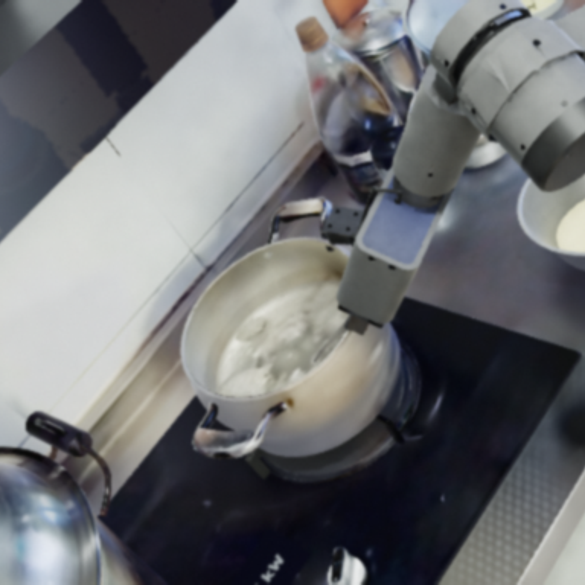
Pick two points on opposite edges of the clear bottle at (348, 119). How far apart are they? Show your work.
Actual size ≈ 10.0 cm
Edge pixels: (320, 136), (388, 96)
Size in pixels = sqrt((388 - 320)^2 + (136 - 96)^2) = 79 px
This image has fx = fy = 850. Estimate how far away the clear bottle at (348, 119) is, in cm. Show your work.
Distance from the camera = focal length * actual size / size in pixels = 850 * 10.0 / 79 = 107.6 cm
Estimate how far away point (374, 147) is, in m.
1.07
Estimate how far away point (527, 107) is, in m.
0.43
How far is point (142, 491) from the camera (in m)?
1.00
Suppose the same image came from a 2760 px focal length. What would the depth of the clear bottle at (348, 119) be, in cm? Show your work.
Distance from the camera = focal length * actual size / size in pixels = 2760 * 10.0 / 79 = 349.4 cm
